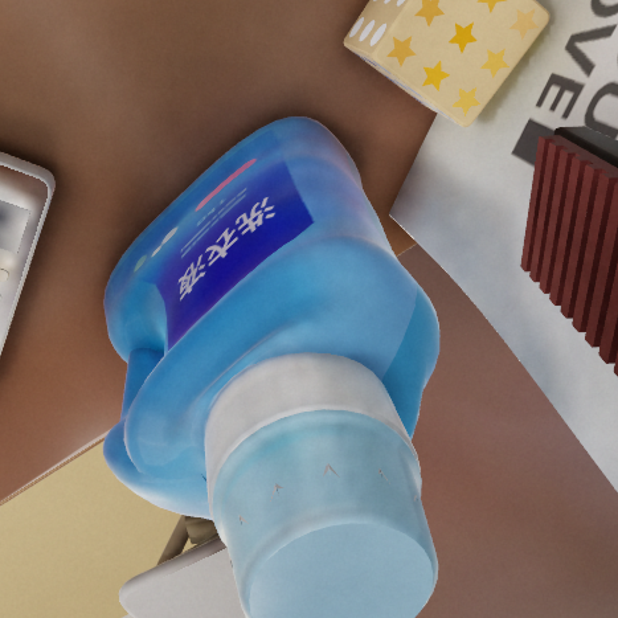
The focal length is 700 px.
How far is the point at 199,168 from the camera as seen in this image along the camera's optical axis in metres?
0.360

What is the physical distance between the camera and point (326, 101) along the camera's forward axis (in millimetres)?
356

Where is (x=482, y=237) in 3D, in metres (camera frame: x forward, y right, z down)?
(0.320, 0.077, -0.032)

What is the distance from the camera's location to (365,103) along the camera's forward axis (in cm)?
36.0

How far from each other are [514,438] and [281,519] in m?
0.443

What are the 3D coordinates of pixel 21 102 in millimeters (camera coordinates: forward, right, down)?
(330, -138, -99)

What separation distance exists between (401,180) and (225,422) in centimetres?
22.7

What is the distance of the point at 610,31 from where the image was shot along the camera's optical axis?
0.903 ft

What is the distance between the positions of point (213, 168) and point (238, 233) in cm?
9.1

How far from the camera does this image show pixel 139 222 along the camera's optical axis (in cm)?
36.8

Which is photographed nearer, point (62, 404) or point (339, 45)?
point (339, 45)

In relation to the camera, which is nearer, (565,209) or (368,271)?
(565,209)

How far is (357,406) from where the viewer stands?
0.184 m

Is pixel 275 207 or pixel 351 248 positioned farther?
pixel 275 207

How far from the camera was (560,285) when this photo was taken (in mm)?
102

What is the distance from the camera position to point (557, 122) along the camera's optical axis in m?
0.291

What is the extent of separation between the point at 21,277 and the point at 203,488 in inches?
7.09

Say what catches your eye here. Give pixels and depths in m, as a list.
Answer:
- blue detergent jug (278, 312): 0.217 m
